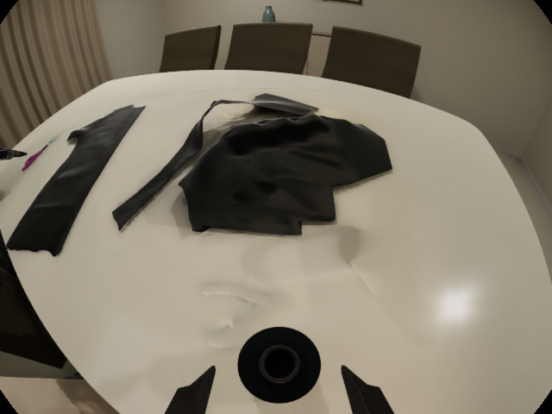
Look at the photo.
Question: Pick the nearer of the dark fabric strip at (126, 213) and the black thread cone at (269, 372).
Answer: black thread cone

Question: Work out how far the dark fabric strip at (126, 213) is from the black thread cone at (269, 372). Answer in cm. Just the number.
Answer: 33.3

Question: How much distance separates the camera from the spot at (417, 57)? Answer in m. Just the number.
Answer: 0.795

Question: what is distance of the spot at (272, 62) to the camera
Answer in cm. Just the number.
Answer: 106.2

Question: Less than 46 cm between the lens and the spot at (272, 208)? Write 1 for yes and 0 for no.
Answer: 1

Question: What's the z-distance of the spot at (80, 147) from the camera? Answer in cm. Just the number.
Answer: 49.1

